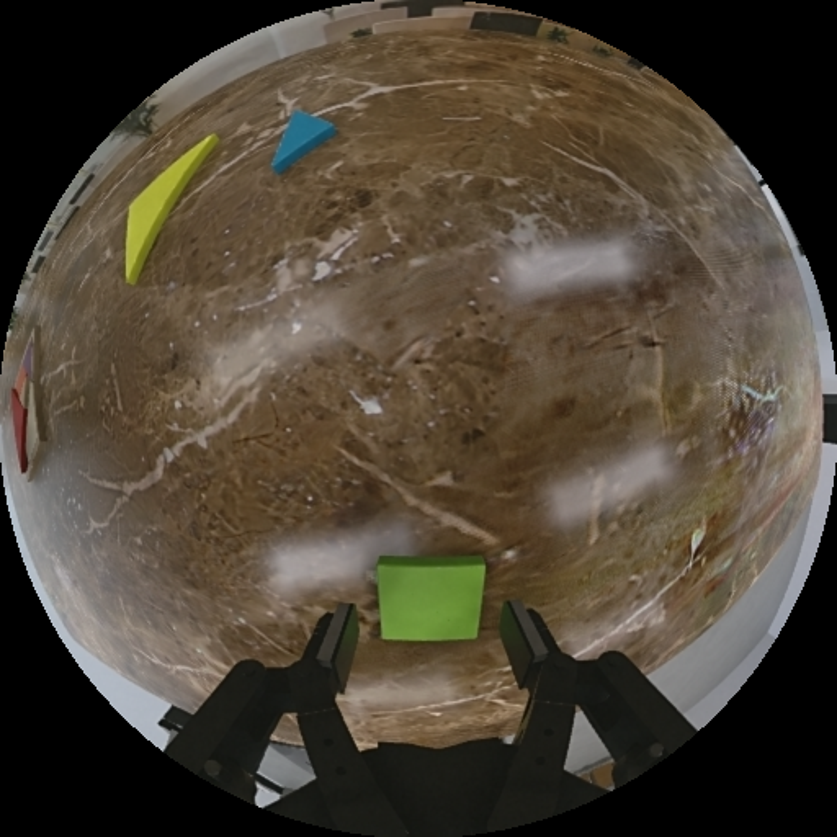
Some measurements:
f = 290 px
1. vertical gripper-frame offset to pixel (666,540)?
Up: 1.2 centimetres
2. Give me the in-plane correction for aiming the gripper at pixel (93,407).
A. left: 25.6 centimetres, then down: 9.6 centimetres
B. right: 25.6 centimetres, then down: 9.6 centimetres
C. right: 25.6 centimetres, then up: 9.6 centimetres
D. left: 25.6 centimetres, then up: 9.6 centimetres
D. left: 25.6 centimetres, then up: 9.6 centimetres
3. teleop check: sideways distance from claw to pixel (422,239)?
Left: 0.3 centimetres
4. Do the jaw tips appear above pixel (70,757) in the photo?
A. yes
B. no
A. yes
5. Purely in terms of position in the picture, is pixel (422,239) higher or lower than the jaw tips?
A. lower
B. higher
B. higher
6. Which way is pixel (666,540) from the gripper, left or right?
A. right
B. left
A. right
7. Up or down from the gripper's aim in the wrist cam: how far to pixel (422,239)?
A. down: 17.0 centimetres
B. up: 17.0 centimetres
B. up: 17.0 centimetres
